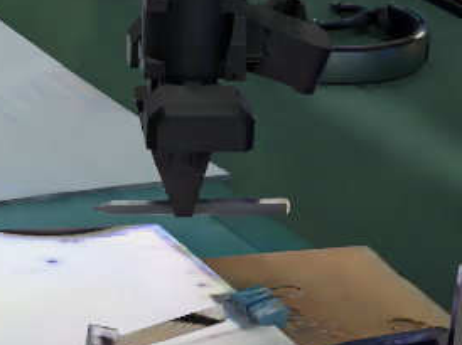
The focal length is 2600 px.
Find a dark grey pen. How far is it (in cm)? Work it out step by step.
Position in the image: (252, 209)
Edge pixels: (195, 207), (289, 207)
Apparent size = 289 - 195 = 94 px
Actual size ~ 5.8 cm
Distance from the camera = focal length * actual size / apparent size = 2600 * 5.8 / 94 = 160.4 cm
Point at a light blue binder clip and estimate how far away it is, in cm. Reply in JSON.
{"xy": [250, 300], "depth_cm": 159.2}
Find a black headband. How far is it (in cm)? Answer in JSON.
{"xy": [346, 71], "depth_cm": 205.6}
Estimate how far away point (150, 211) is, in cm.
159.4
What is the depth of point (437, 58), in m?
2.139
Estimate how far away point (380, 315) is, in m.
1.613
